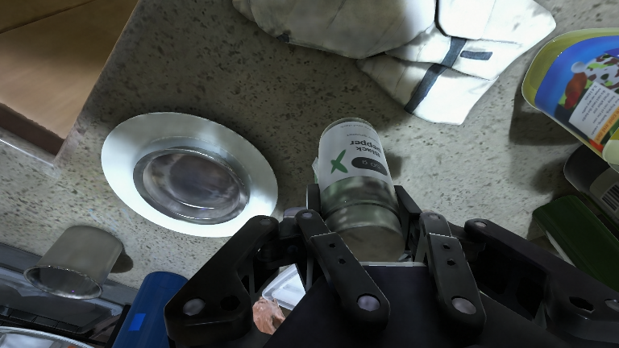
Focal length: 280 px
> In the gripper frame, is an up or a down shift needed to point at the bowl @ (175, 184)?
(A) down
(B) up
(A) down
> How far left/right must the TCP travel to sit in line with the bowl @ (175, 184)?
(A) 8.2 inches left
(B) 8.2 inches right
(A) 8.2 inches left
